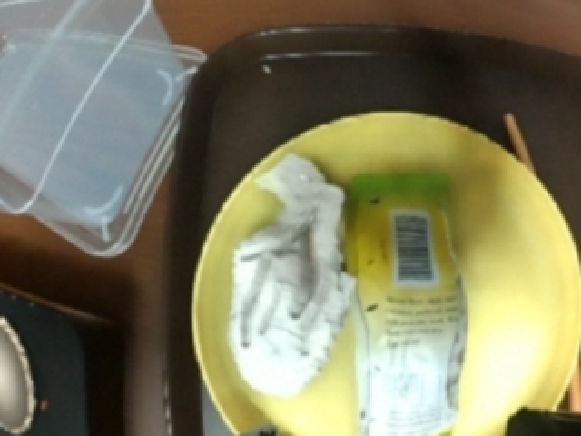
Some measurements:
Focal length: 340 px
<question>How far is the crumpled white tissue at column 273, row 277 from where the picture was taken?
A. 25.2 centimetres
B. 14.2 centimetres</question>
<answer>B</answer>
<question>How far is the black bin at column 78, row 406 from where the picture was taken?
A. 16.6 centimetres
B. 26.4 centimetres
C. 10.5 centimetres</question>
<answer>A</answer>
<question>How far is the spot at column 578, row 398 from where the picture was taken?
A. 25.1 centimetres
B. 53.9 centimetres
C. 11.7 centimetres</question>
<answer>C</answer>
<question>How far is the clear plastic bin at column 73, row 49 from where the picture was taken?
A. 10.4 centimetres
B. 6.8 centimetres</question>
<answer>A</answer>
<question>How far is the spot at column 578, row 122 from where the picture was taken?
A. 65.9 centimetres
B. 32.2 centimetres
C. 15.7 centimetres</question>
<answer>C</answer>
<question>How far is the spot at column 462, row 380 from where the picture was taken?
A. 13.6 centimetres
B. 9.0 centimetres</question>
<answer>A</answer>
